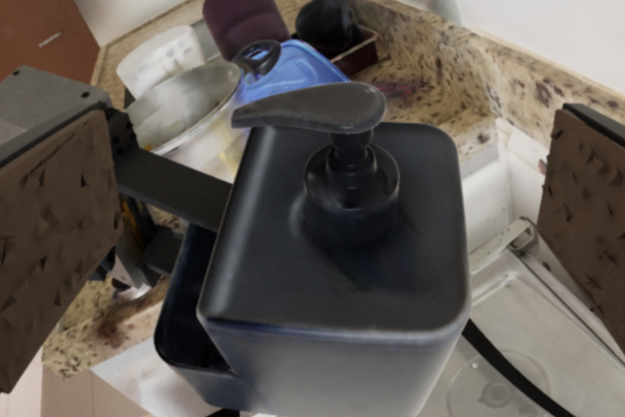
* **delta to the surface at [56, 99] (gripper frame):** Left 15.2cm, down 2.1cm, forward 15.2cm
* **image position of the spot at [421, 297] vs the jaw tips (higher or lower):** Lower
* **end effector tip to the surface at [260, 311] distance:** 7.2cm
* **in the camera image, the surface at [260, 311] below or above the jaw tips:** Below
